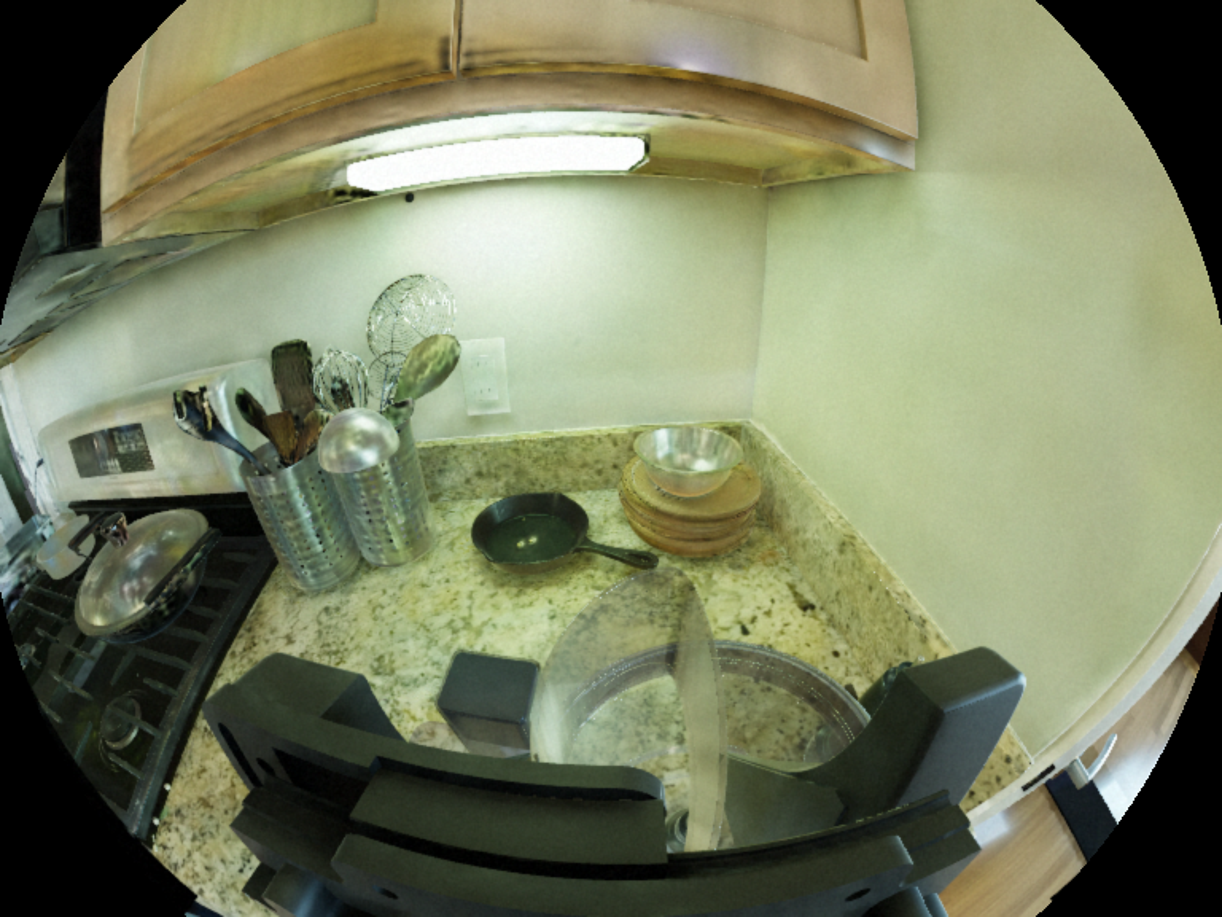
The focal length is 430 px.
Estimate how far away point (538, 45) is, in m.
0.179
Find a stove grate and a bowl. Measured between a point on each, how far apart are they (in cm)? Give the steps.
Stove grate: at (186, 696), depth: about 25.6 cm
Bowl: at (700, 459), depth: about 59.2 cm
Gap in the image plane: about 65.3 cm
Depth gap = 59.2 - 25.6 = 33.6 cm
Distance = sqrt(gap in the image plane^2 + depth gap^2) = sqrt(65.3^2 + 33.6^2) = 73.4 cm
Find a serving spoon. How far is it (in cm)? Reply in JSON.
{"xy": [436, 352], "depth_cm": 44.1}
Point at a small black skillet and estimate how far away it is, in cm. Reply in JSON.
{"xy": [537, 524], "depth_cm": 60.4}
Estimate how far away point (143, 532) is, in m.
0.327
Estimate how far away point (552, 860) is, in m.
0.024
